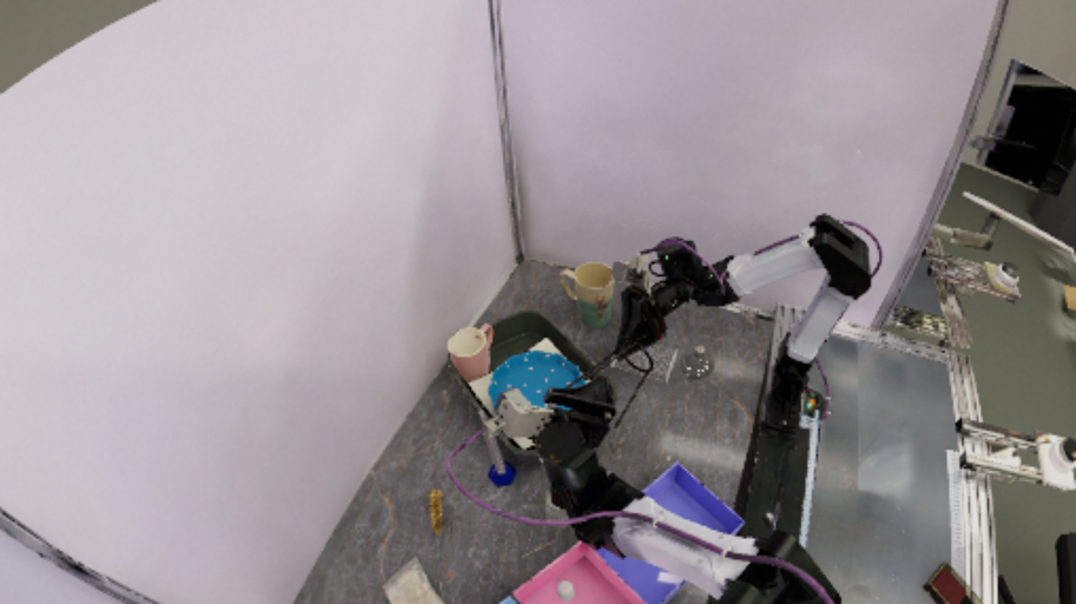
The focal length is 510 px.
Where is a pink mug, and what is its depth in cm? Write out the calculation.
Position in the image: (468, 347)
Edge pixels: (470, 327), (470, 381)
Apparent span = 381 - 327 = 54 px
Physical span: about 11.7 cm
Depth = focal length * physical span / apparent span = 510 * 11.7 / 54 = 110.5 cm
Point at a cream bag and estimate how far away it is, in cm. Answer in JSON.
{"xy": [423, 600], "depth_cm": 76.4}
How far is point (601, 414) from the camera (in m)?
0.695
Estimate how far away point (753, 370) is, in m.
1.128
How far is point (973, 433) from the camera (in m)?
0.972
